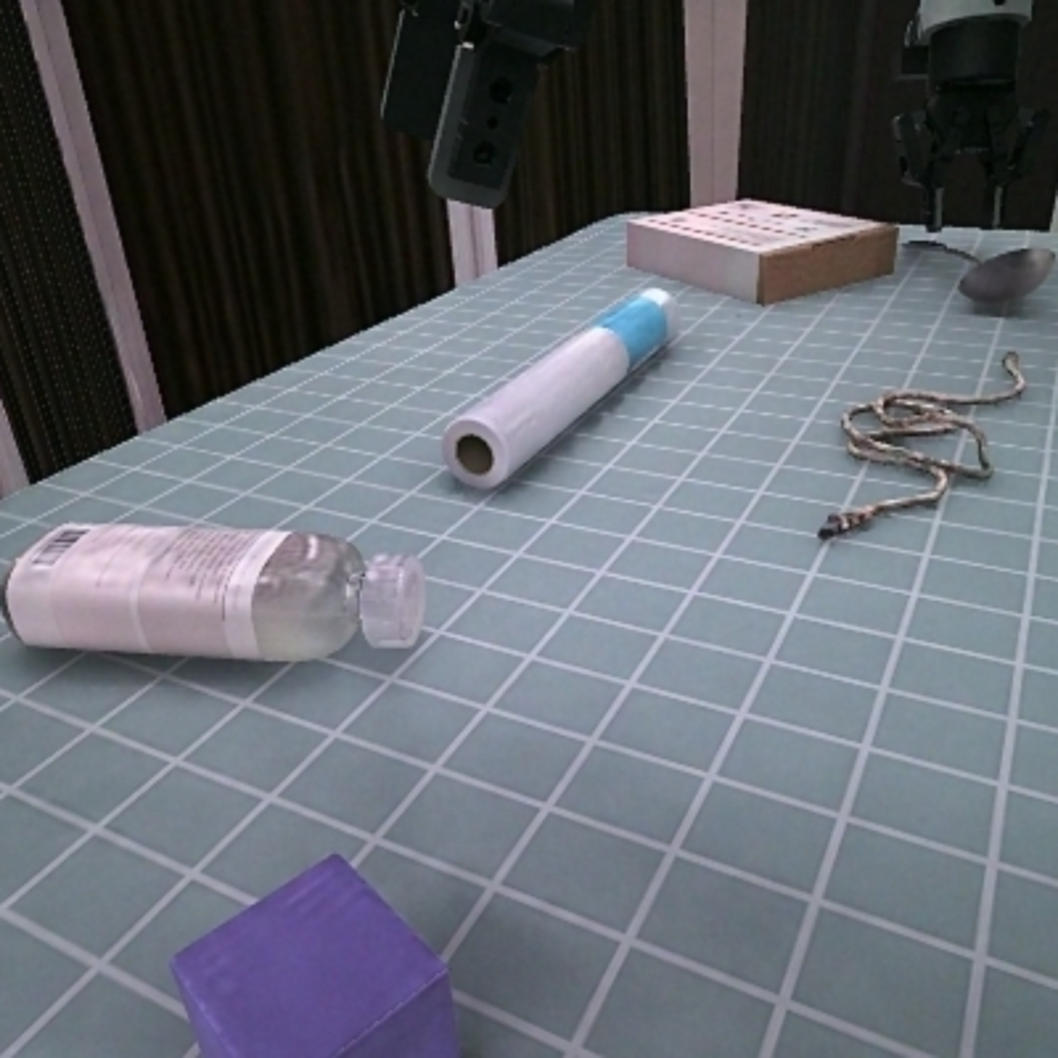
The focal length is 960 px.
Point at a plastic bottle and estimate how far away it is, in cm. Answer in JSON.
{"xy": [231, 607], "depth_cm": 40.2}
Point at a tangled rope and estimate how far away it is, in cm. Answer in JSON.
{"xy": [935, 495], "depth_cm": 52.2}
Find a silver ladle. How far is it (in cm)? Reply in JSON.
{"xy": [1022, 265], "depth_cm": 78.9}
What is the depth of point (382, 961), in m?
0.23
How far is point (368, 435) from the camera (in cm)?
65.3
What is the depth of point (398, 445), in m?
0.64
